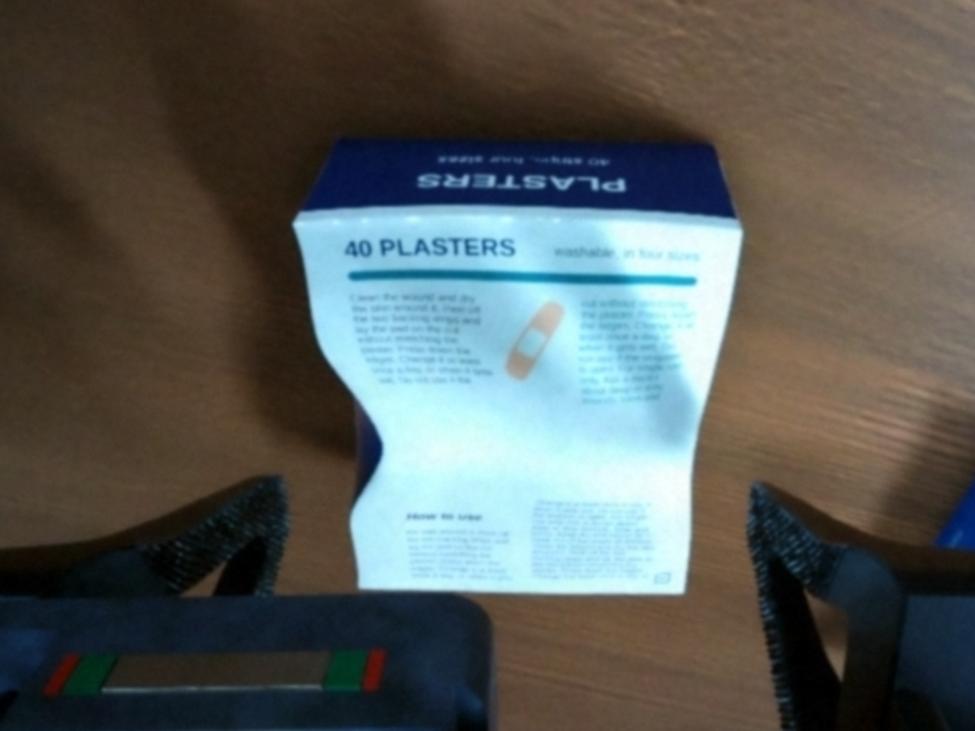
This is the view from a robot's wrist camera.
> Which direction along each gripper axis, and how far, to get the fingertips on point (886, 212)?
right by 8.1 centimeters, up by 4.8 centimeters and forward by 3.8 centimeters
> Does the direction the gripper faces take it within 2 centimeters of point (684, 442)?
no
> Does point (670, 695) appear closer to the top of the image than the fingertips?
no
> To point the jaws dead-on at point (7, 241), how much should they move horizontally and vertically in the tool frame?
left by 11.7 centimeters and up by 3.9 centimeters
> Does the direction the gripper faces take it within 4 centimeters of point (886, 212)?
no
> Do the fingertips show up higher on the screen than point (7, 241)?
no
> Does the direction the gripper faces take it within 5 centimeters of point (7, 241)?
no
